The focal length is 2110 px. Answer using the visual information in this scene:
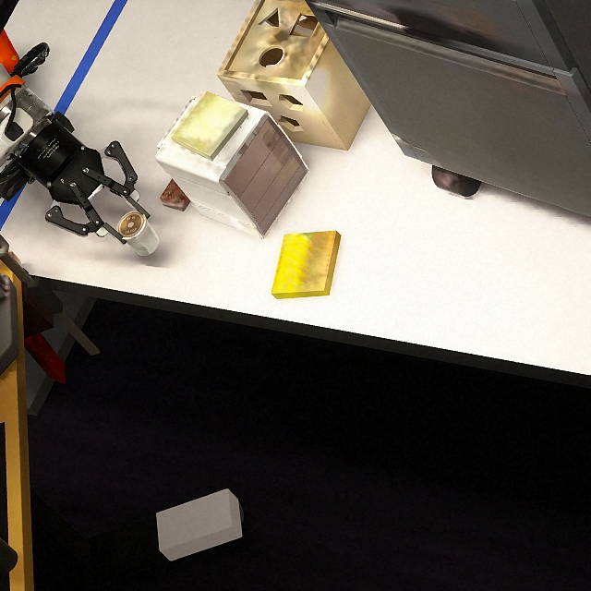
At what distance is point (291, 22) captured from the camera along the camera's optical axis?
2.72 m

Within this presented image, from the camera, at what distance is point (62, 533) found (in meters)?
3.34

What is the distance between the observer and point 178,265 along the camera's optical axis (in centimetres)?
276.8

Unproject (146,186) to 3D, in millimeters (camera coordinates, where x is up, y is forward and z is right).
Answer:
(149, 2873, -203)

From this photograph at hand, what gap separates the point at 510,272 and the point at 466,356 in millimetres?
118

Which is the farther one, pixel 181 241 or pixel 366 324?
pixel 181 241

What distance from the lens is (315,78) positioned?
2659 millimetres

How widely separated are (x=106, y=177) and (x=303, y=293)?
30.1cm

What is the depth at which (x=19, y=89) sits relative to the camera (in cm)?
269.3

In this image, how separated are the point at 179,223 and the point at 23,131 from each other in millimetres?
264

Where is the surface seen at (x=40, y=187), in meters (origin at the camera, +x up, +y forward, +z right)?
(0.151, 2.961, -0.359)

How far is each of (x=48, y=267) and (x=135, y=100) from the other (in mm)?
282

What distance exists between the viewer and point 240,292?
8.849 ft

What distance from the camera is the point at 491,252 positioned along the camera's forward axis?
256.0 centimetres

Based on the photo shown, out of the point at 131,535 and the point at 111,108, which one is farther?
the point at 131,535

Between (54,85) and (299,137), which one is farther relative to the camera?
(54,85)

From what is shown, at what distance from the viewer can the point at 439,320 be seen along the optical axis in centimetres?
253.8
